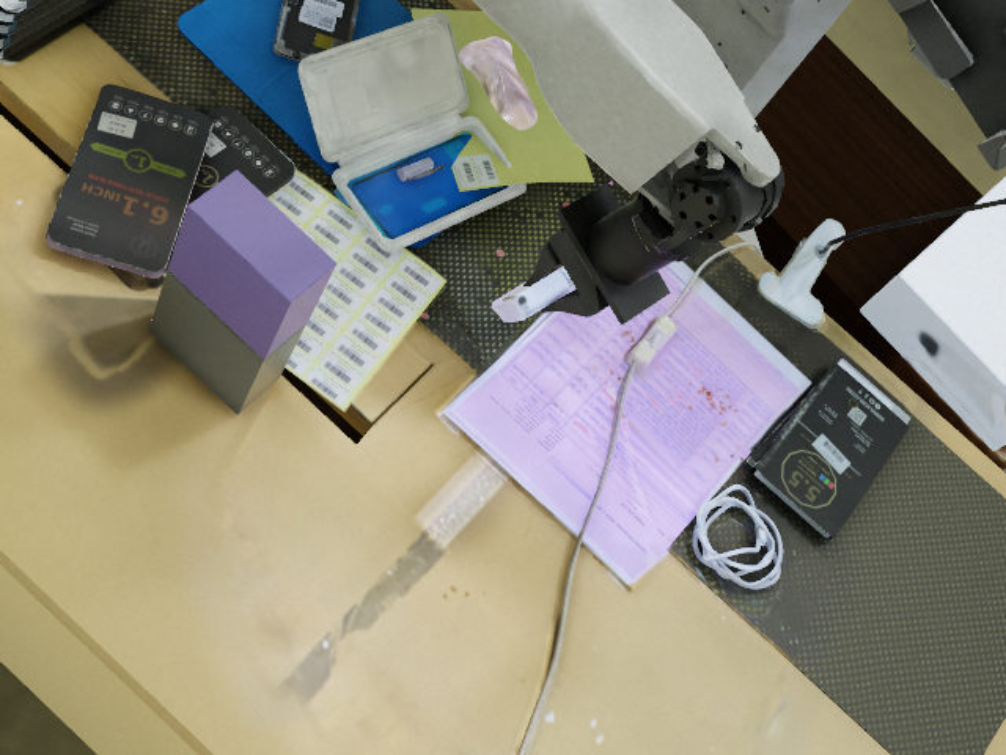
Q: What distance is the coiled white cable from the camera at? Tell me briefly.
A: 1.28 meters from the camera.
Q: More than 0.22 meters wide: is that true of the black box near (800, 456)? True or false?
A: false
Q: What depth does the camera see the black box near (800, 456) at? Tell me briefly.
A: It's about 1.33 meters away.
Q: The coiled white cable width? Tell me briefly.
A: Roughly 0.09 meters.
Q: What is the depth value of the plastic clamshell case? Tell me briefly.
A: That's 1.33 meters.
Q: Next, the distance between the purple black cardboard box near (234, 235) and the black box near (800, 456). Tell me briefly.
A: Somewhere around 0.57 meters.
